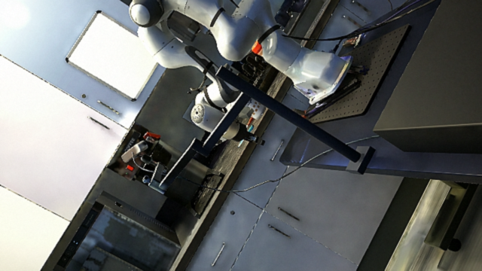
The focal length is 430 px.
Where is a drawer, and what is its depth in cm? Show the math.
Position in the image: (212, 246)
Edges: (207, 230), (240, 249)
Size in the image = √((240 - 207)² + (249 - 230)²) = 38 px
True size ≈ 16.4 cm
Distance from the camera = focal length × true size / size in the image = 430 × 16.4 / 38 = 185.6 cm
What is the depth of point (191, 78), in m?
2.397
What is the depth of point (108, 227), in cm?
174.5
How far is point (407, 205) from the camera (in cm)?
201.3
